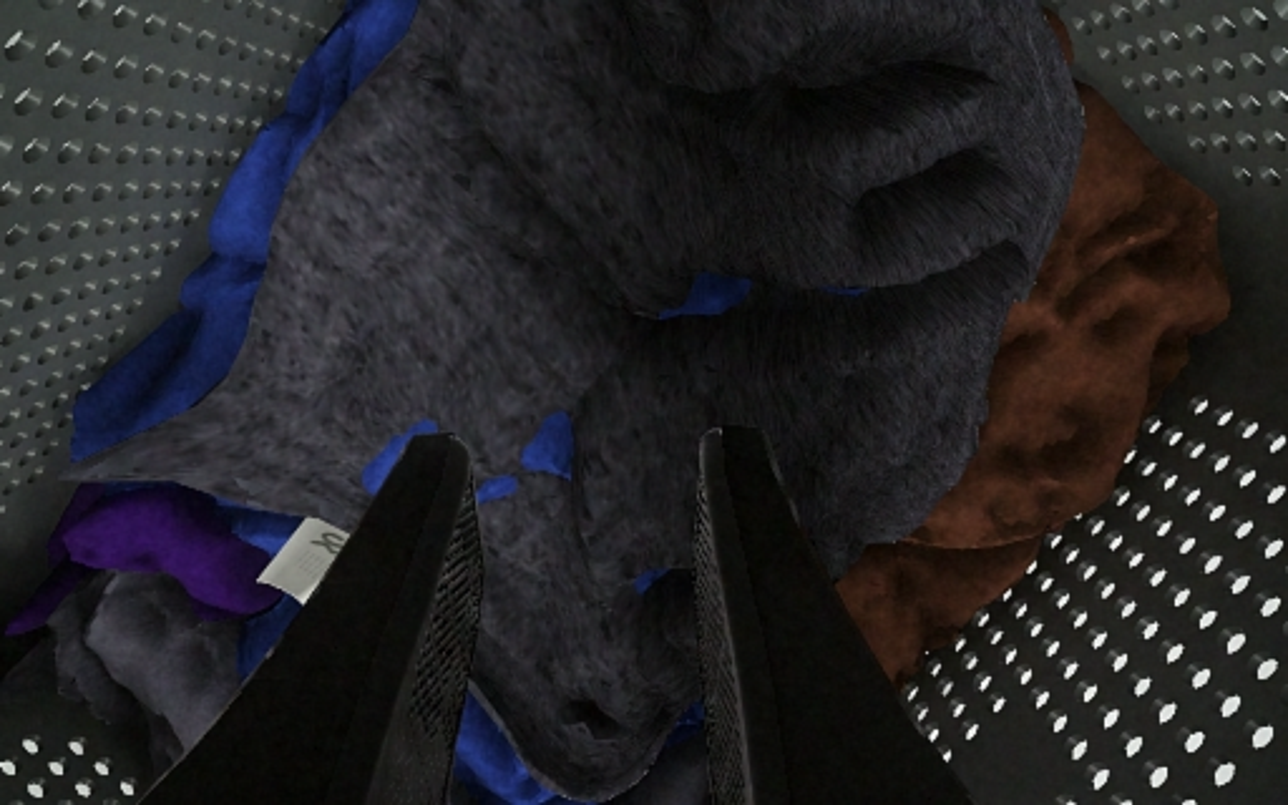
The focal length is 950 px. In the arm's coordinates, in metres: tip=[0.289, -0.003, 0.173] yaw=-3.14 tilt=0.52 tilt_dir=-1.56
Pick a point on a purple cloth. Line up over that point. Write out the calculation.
Purple cloth: pixel (207, 569)
Spot straight below the gripper: (622, 308)
Offset right in the image: about -0.121 m
Offset up in the image: about -0.079 m
Image right, in the arm's axes = (cos(yaw), sin(yaw)) = (cos(-3.14), sin(-3.14)) = (-1.000, -0.002)
Image up, in the arm's axes = (-sin(yaw), cos(yaw)) = (0.002, -1.000)
Move = offset right * image right + offset up * image up = -0.121 * (-1.000, -0.002) + (-0.079) * (0.002, -1.000) = (0.121, 0.079) m
Target = tip + move = (0.289, -0.003) + (0.121, 0.079) = (0.410, 0.076) m
Distance to move = sqrt(0.121^2 + 0.079^2) = 0.145 m
Lined up before the move (within 0.02 m)? 0.145 >= 0.02, so no
